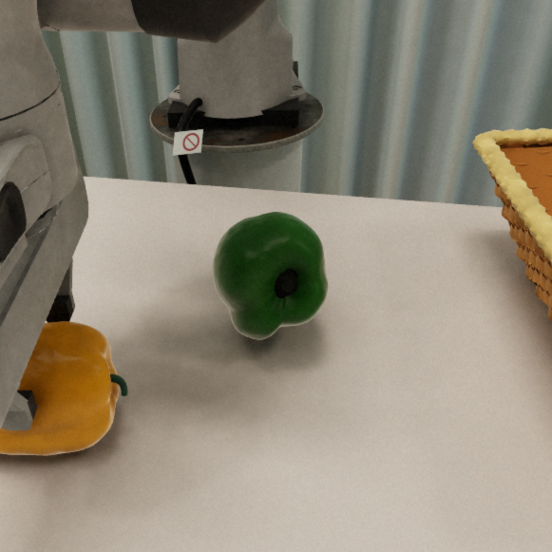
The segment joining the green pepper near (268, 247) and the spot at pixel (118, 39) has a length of 5.6 feet.
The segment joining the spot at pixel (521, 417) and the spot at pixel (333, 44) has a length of 5.3 feet.
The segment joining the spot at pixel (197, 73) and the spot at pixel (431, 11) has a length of 3.7 feet.
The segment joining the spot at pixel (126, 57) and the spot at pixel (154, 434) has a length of 5.8 feet.
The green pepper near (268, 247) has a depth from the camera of 1.3 feet.
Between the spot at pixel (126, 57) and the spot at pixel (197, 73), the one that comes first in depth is the spot at pixel (197, 73).
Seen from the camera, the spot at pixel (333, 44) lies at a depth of 6.0 feet.
